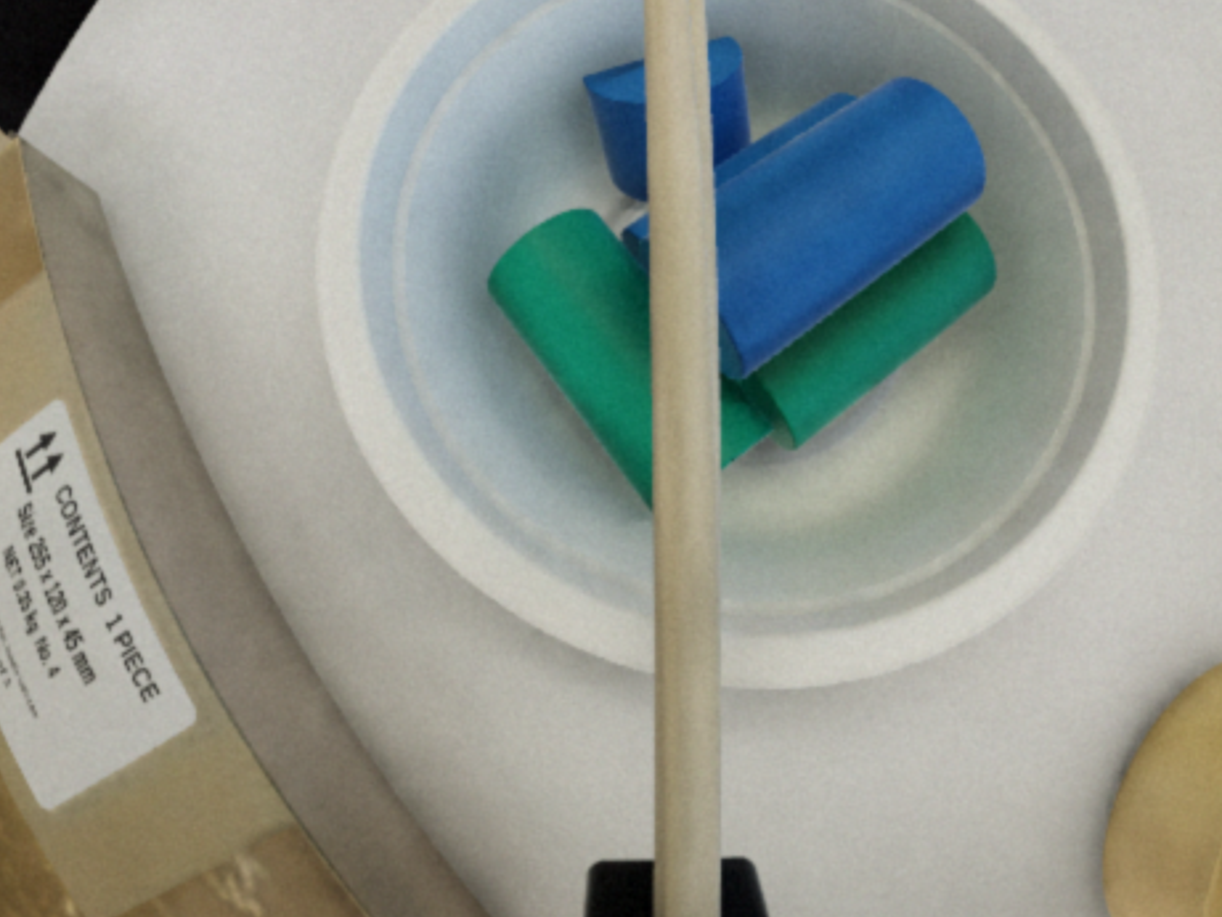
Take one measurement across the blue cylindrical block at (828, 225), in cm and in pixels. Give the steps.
Actual span ≈ 2.9 cm
Opposite edges: (773, 151), (871, 282)
Apparent span = sqrt((871 - 773)^2 + (282 - 151)^2) = 164 px
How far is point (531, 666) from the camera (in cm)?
16.3
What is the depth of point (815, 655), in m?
0.104
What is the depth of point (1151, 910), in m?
0.118
